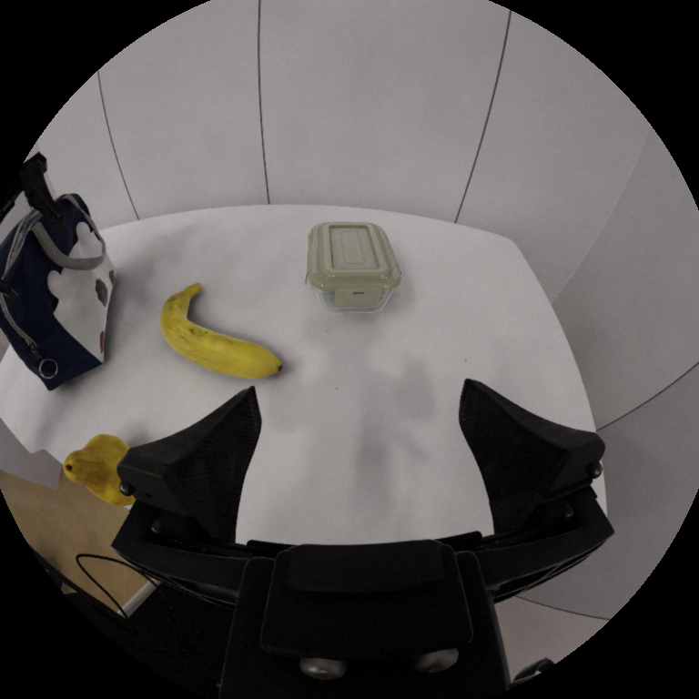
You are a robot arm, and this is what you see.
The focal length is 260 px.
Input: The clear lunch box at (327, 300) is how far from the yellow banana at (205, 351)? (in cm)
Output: Close to 13.9 cm.
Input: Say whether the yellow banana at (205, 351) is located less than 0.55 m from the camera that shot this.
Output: Yes.
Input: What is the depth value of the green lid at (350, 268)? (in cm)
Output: It's roughly 26.2 cm from the lens.
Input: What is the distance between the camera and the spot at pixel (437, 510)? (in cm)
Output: About 19.0 cm from the camera.
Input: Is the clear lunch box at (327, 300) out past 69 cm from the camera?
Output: No.
